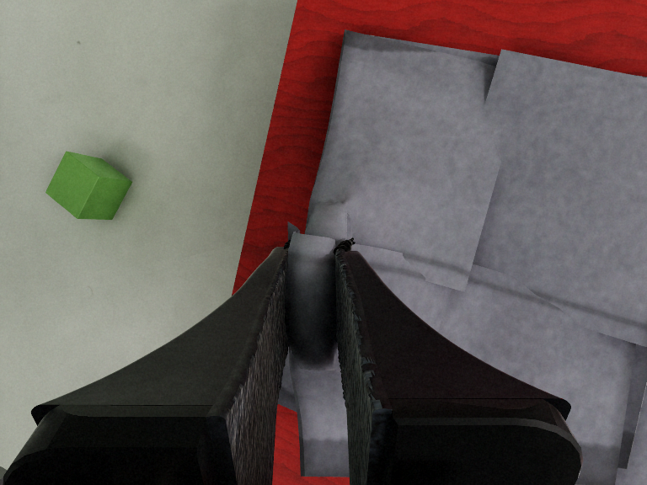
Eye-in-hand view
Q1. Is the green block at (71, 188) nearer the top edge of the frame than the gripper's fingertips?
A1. yes

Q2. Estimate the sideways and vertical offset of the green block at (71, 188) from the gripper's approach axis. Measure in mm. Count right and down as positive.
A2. -174, 40

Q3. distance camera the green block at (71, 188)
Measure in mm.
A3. 280

